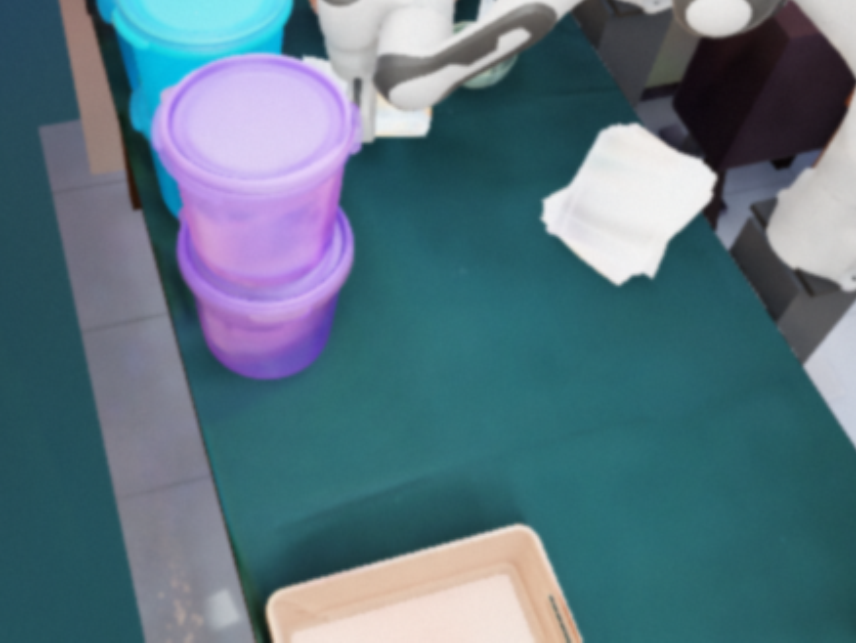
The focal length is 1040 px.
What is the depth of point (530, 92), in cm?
169.5
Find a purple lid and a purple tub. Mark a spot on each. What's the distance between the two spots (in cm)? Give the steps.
Purple lid: at (276, 100), depth ≈ 114.2 cm
Purple tub: at (276, 227), depth ≈ 111.7 cm
Gap in the image plane ≈ 14.0 cm
Depth gap = 114.2 - 111.7 = 2.5 cm
Distance = √(gap in the image plane² + depth gap²) = √(14.0² + 2.5²) = 14.2 cm
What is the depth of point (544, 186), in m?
1.578
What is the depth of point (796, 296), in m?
1.501
